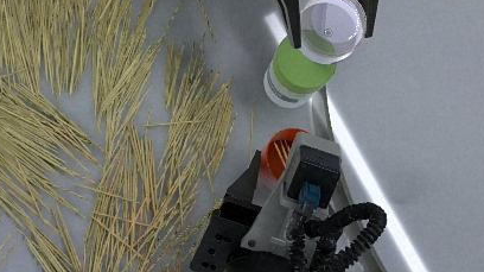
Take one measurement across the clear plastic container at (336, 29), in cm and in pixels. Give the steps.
True size ≈ 4.7 cm
Edge pixels: (301, 25), (366, 27)
Size in pixels = √((366 − 301)² + (27 − 25)²) = 65 px
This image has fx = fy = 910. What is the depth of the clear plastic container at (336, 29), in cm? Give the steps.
Depth = focal length × true size / size in pixels = 910 × 4.7 / 65 = 65.8 cm
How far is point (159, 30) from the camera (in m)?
0.802
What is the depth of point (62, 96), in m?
0.769
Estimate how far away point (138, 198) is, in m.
0.753
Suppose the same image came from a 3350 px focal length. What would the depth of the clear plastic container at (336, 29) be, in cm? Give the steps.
Depth = focal length × true size / size in pixels = 3350 × 4.7 / 65 = 242.2 cm
